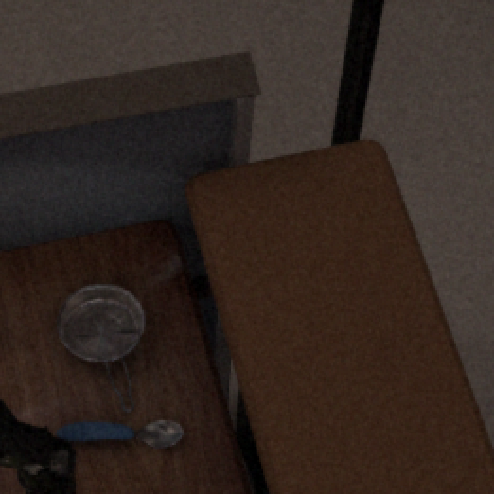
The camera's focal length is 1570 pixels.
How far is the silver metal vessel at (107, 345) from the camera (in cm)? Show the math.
True size ≈ 8.9 cm
Opposite edges: (87, 366), (143, 311)
Size in the image = √((143 - 87)² + (366 - 311)²) = 78 px
Depth = focal length · true size / size in the image = 1570 · 8.9 / 78 = 179.1 cm
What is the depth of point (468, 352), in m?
2.447
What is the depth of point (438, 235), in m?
2.546
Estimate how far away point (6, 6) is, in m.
2.824
